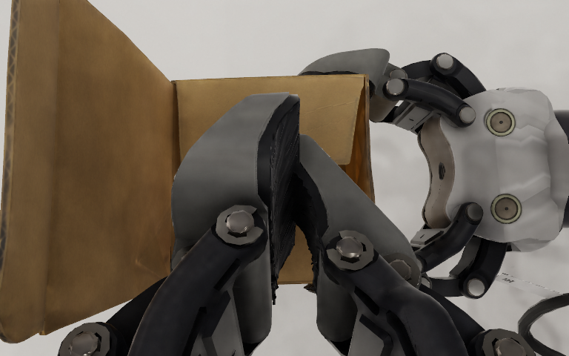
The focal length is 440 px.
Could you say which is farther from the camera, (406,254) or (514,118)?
(514,118)

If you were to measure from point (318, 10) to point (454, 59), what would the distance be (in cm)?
18.5

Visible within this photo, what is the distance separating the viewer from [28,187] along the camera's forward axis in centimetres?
8.2

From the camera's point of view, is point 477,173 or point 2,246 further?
point 477,173

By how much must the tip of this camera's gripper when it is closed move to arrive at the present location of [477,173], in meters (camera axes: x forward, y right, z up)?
(0.064, 0.083, -0.009)

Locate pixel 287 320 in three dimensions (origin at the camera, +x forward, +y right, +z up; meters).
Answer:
(0.337, 0.002, -0.109)

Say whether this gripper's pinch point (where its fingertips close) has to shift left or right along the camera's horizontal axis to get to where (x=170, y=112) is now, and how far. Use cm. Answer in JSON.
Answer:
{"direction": "left", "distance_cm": 4.8}

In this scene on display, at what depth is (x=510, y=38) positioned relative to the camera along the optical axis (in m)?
0.361

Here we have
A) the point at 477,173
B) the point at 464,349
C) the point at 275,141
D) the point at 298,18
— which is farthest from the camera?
the point at 298,18

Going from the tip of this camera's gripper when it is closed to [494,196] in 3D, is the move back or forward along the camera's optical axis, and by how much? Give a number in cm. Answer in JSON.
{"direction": "forward", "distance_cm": 6.3}

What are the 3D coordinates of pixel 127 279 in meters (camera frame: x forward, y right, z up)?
(0.131, -0.047, -0.030)

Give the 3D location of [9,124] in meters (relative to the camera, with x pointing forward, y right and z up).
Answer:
(0.075, -0.047, 0.009)

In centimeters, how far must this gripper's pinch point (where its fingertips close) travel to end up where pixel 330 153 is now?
4.6

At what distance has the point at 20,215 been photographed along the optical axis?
0.079m

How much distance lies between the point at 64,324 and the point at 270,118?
0.065 metres

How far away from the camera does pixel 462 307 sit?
1.103ft

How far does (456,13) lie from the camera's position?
364 millimetres

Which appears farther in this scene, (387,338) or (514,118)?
(514,118)

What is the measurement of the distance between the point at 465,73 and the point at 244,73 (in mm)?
197

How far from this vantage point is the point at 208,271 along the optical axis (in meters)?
0.073

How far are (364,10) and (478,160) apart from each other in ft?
0.707

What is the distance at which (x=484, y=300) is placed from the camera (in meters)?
0.337

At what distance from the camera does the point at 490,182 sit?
0.640 feet

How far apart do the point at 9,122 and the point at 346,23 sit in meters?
0.328

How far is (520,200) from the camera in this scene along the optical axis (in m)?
0.194

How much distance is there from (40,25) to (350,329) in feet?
0.299

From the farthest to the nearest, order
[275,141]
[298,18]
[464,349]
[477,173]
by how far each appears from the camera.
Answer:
1. [298,18]
2. [477,173]
3. [275,141]
4. [464,349]
